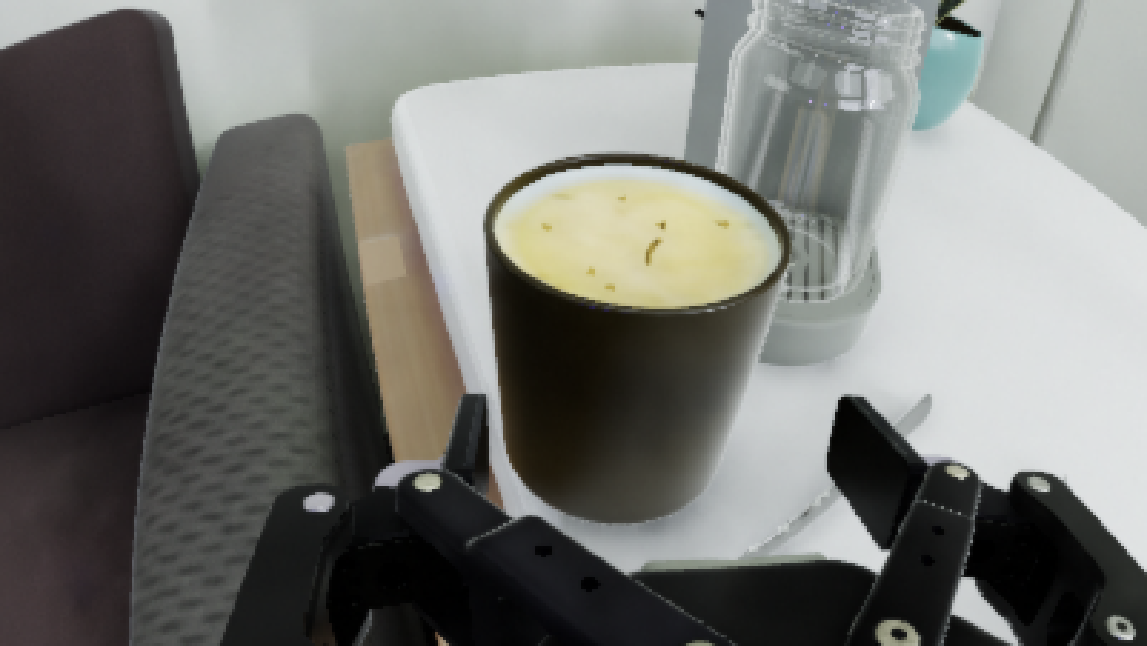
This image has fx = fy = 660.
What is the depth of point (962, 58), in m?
0.434
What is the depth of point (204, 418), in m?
0.328
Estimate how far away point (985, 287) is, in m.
0.343
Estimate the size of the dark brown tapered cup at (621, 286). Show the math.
Actual size ≈ 12.3 cm
Endpoints: (552, 506), (663, 157)
Size in the image = √((663 - 552)² + (506 - 157)²) = 366 px
